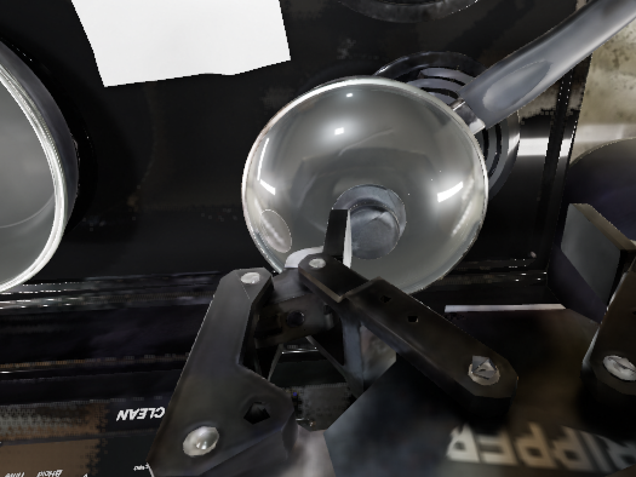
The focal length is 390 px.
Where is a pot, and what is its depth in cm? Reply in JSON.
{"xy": [487, 109], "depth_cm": 29.3}
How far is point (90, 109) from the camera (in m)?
0.361
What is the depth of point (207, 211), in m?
0.412
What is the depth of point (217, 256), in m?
0.437
